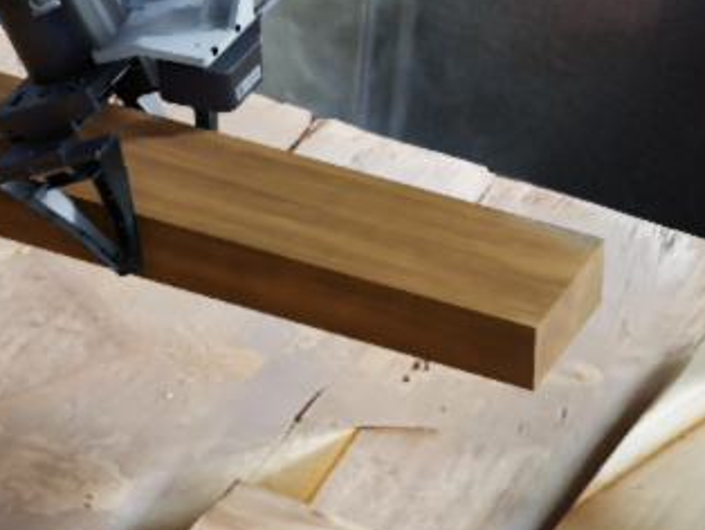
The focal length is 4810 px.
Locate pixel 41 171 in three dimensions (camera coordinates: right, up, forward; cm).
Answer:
(-15.3, 4.6, 236.7)

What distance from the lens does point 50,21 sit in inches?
93.27

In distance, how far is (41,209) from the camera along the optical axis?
2.394 m

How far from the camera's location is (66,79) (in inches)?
93.73

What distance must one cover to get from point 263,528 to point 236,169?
198 millimetres

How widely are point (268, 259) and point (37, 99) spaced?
0.456 ft

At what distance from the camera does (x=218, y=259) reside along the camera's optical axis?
2.378 meters

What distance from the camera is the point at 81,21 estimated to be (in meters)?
2.372

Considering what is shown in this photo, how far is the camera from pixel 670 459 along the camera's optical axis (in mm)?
2352

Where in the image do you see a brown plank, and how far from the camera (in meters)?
[297, 248], 2.364 meters

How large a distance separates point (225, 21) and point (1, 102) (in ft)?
0.539

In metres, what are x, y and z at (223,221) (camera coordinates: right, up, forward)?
(-0.064, 0.022, 2.382)

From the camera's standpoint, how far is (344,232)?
7.794 feet

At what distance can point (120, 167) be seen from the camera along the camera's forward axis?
236.6 centimetres

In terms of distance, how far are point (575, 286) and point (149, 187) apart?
0.733 ft
